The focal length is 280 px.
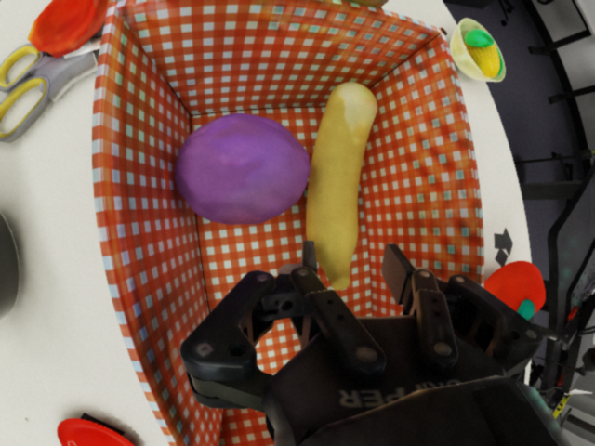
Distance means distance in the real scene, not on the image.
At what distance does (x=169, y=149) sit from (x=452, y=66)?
16.8 cm

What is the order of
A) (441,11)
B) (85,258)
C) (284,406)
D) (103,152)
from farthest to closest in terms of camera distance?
(441,11) > (85,258) > (103,152) > (284,406)

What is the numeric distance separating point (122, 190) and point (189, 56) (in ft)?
0.267

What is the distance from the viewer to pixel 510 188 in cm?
27.7

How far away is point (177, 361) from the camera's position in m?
0.117

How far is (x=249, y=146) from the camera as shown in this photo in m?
0.132

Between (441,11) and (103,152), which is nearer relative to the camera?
(103,152)

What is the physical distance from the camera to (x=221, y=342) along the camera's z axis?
0.079 meters

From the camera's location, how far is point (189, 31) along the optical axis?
10.3 centimetres

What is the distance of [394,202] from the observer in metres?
0.182

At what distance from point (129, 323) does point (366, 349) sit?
0.276ft

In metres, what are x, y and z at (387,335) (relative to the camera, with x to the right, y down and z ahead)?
(0.031, 0.039, 0.088)

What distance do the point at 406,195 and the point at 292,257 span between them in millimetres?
91

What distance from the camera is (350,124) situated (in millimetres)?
161

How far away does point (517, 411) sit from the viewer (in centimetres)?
3.0

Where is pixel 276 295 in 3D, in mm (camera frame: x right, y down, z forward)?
(-9, 31, 117)

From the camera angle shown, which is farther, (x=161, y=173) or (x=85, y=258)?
(x=85, y=258)
